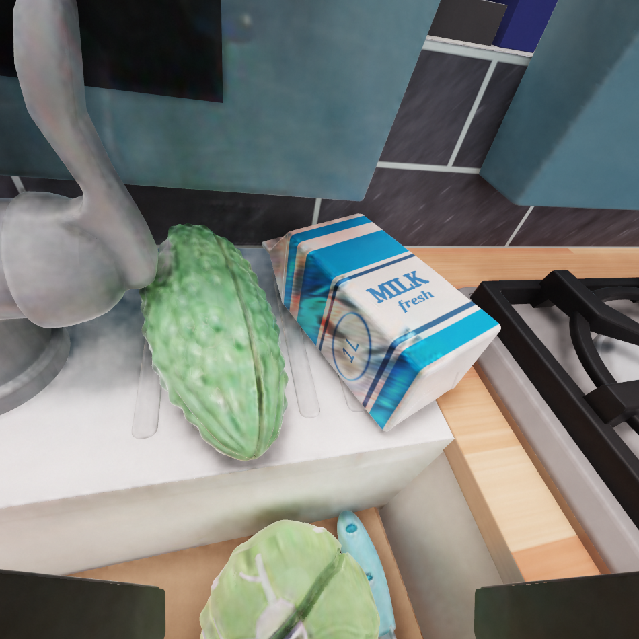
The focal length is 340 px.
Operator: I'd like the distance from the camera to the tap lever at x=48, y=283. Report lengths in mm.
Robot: About 82 mm from the camera.
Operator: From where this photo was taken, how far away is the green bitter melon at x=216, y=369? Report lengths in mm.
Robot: Roughly 90 mm from the viewpoint.
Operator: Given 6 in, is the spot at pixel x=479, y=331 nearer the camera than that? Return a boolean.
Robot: True
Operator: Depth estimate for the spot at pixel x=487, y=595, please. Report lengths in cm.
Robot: 7.6 cm, roughly.
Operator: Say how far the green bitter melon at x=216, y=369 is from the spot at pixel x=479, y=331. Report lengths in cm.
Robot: The distance is about 7.9 cm.
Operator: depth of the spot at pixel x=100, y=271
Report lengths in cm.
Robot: It's roughly 8.9 cm from the lens.
